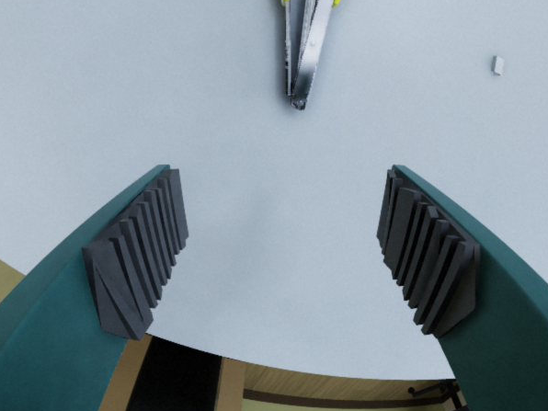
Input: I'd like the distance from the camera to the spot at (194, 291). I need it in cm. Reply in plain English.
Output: Along the camera's viewing axis, the spot at (194, 291) is 24.0 centimeters out.
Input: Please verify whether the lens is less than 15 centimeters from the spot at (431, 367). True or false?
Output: False
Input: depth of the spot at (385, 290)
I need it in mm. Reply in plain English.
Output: The camera sees the spot at (385, 290) at a depth of 238 millimeters.
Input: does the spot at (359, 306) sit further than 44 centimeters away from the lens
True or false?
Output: False
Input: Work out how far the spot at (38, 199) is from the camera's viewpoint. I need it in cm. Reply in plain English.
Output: In this image, the depth of the spot at (38, 199) is roughly 20.0 centimeters.
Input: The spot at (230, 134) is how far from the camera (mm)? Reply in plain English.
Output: The spot at (230, 134) sits 178 millimeters from the camera.
